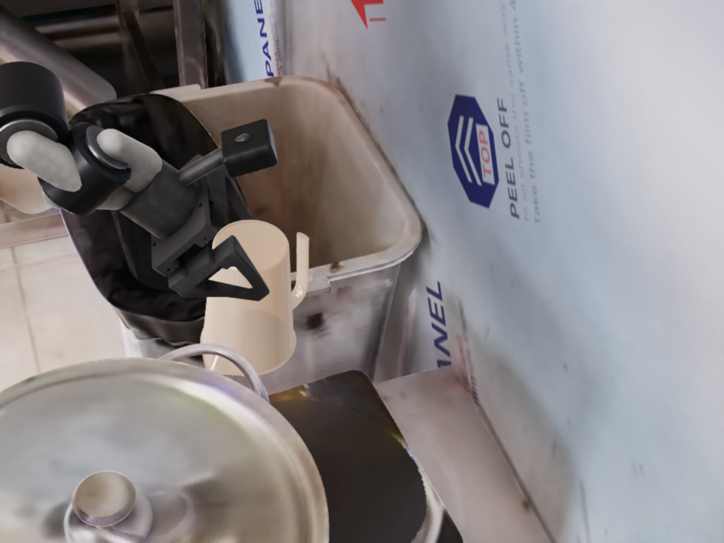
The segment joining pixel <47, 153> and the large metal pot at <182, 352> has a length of 0.18 metres.
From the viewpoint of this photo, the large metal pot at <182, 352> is 0.80 metres away.
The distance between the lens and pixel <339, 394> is 1.29 metres.
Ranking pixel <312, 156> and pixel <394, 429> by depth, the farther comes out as pixel <312, 156>.
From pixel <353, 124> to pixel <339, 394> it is 0.43 metres.
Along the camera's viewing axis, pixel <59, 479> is 0.70 metres out.
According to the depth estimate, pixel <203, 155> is 1.57 metres from the camera.
